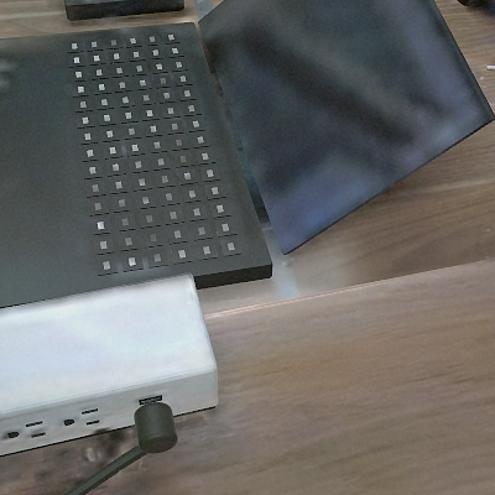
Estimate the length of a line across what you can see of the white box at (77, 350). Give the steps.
Physical size ≈ 8.3 cm
Endpoints: (65, 295), (96, 435)
Size in pixels = sqrt((96 - 65)^2 + (435 - 295)^2) = 143 px
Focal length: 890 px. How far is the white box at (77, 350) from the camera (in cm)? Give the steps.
Depth = focal length * physical size / size in pixels = 890 * 8.3 / 143 = 51.7 cm
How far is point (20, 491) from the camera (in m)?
0.493
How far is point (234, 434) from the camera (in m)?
0.525
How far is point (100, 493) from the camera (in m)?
0.497
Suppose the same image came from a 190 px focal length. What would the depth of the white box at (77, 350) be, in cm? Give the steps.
Depth = focal length * physical size / size in pixels = 190 * 8.3 / 143 = 11.0 cm
